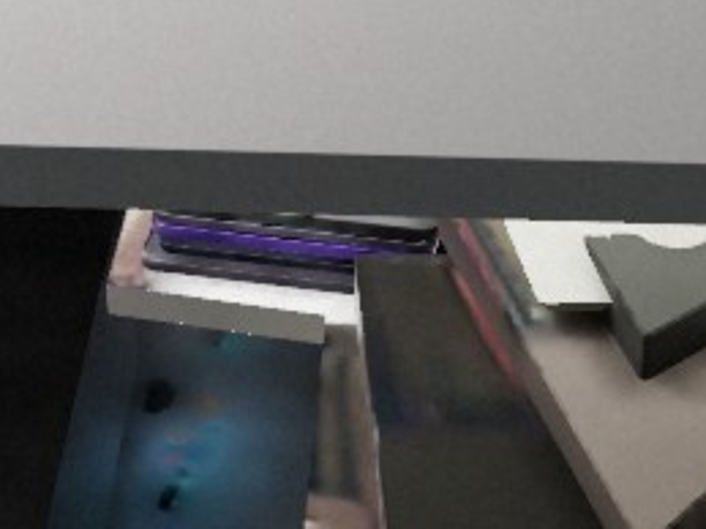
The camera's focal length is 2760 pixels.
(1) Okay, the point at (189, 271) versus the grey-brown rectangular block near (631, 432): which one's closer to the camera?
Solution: the grey-brown rectangular block near (631, 432)
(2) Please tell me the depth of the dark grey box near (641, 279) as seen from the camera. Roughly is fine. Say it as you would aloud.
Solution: one hundred thirty-three centimetres
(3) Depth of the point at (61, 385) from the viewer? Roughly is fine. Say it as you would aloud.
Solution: two hundred twenty-three centimetres
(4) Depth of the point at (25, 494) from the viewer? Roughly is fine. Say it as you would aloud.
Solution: two hundred twelve centimetres
